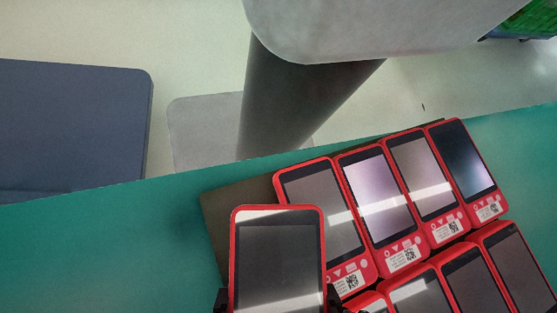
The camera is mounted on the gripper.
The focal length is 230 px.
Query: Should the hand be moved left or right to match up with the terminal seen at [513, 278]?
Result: I'm going with right.
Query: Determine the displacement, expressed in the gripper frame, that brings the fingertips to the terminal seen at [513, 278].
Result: Shift 24.5 cm right, 3.9 cm down and 5.3 cm forward.
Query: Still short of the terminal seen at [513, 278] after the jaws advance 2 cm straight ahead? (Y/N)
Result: Y
